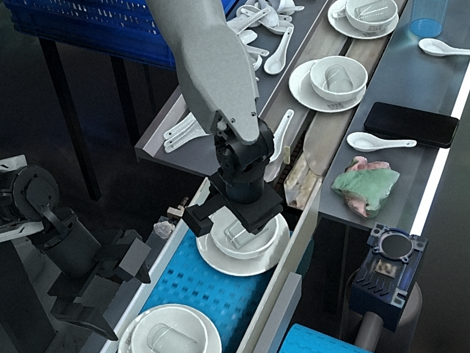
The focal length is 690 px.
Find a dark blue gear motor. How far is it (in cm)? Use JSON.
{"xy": [389, 305], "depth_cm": 104.9}
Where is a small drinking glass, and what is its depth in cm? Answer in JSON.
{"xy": [169, 346], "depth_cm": 99.5}
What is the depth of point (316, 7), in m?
1.61
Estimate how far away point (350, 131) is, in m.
1.33
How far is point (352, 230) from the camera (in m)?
2.19
